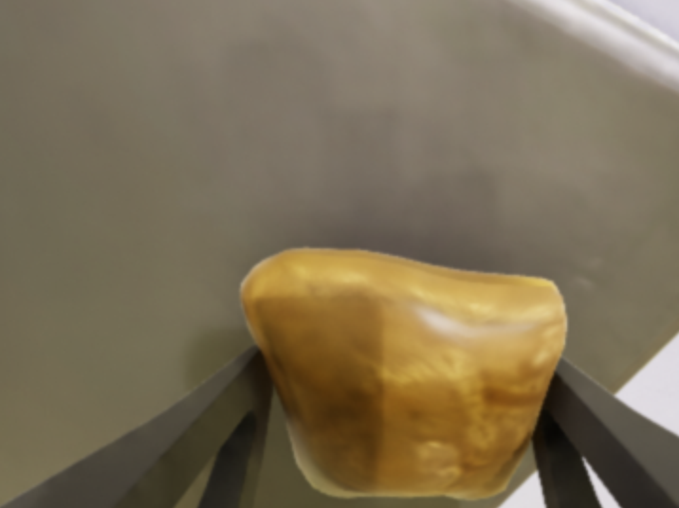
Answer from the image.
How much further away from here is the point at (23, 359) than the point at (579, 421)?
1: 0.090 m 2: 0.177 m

1

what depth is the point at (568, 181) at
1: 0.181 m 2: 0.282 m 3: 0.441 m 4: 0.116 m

4

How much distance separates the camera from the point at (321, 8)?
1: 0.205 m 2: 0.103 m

2

